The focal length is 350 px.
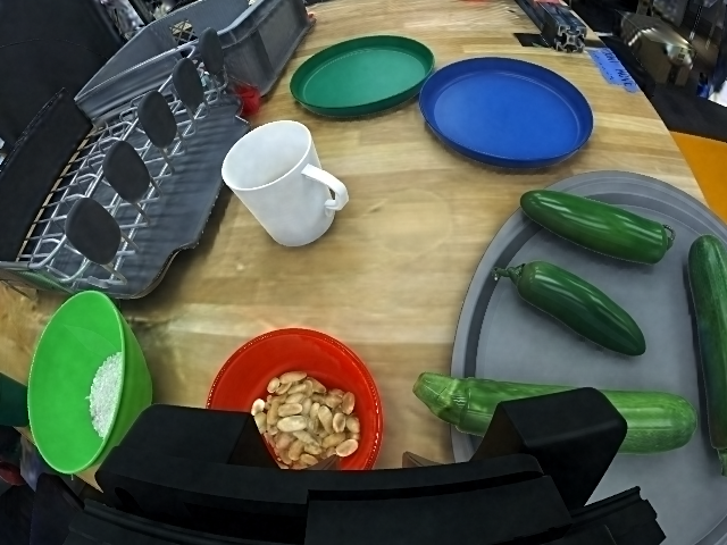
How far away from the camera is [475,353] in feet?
0.729

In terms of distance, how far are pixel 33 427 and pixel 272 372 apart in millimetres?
246

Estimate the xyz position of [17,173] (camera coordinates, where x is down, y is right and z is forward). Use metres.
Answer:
(-0.146, -0.506, 0.316)

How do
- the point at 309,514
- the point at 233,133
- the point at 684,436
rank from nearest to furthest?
the point at 309,514
the point at 684,436
the point at 233,133

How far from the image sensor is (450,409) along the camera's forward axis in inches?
6.97

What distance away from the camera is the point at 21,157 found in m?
0.317

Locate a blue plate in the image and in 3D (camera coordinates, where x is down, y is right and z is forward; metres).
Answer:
(515, 108), at (-0.177, 0.164, 0.324)

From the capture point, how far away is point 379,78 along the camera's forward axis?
39.1 centimetres

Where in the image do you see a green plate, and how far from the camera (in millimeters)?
(369, 89), 384 millimeters

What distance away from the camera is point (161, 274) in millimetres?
280

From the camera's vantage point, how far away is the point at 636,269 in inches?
8.67

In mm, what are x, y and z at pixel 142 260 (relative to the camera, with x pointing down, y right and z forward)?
(-12, -222, 302)

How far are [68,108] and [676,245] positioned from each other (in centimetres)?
81.6

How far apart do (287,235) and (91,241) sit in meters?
0.158

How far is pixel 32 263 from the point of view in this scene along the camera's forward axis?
0.663 ft

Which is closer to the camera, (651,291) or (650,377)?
(650,377)

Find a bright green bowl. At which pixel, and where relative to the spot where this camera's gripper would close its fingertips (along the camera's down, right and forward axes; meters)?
(49,392), offset (0.030, -0.307, 0.084)

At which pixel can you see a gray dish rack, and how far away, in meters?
(110,233), 0.221 meters

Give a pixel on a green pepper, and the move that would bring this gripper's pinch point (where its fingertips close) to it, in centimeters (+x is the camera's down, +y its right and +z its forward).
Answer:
(621, 240), offset (-10.9, 18.2, 6.0)

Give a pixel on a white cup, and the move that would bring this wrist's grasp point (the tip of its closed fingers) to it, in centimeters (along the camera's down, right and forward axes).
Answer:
[255,168], offset (-17.4, -9.6, 13.7)

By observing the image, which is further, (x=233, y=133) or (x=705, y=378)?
(x=233, y=133)

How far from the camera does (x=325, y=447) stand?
201mm

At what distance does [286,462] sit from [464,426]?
11.7 cm
